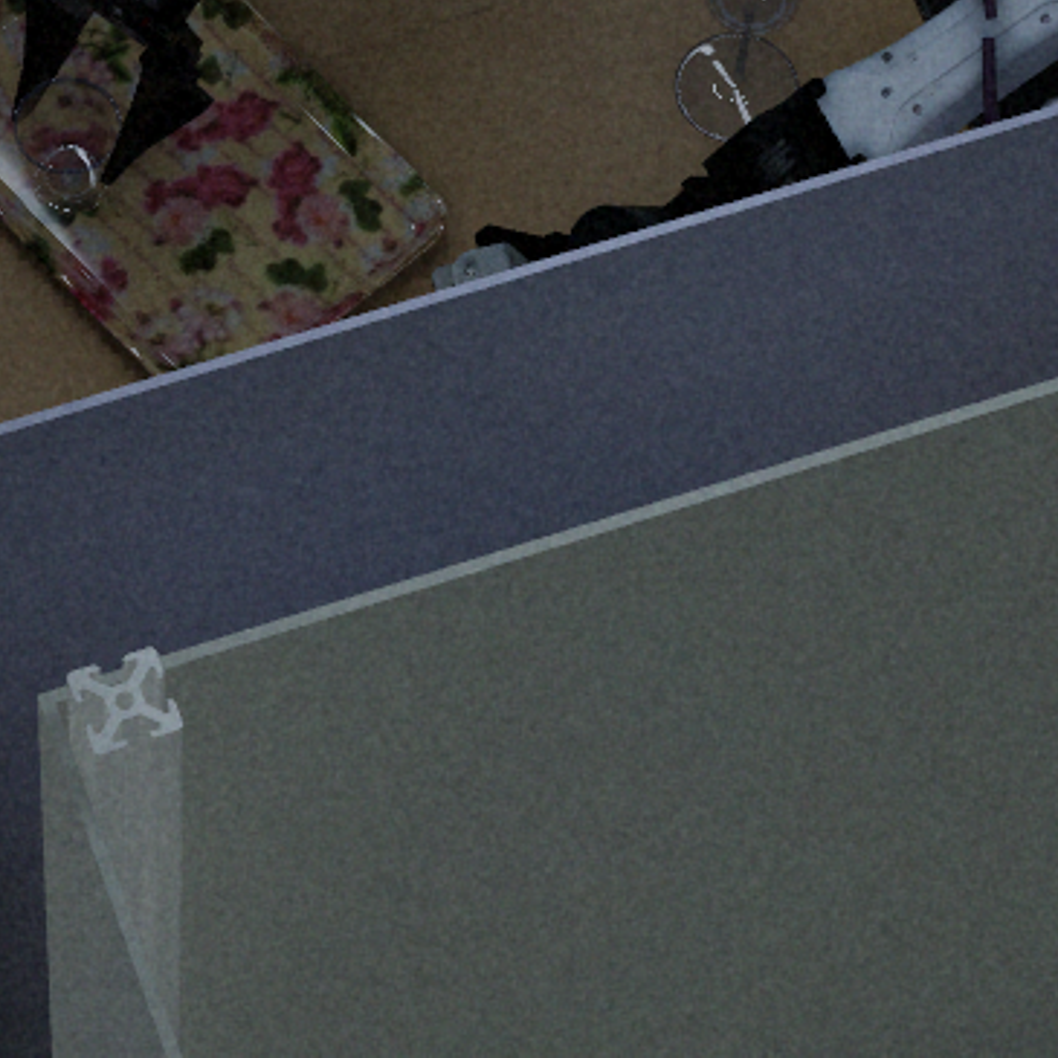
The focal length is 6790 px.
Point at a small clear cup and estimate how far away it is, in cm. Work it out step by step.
Location: (82, 128)
Edge pixels: (68, 78), (68, 214)
Apparent span = 214 - 78 = 136 px
Actual span ≈ 8.3 cm
Distance from the camera = focal length * actual span / apparent span = 6790 * 8.3 / 136 = 414.4 cm
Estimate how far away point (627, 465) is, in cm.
327.8
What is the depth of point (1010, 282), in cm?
323.7
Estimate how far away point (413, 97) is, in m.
4.09
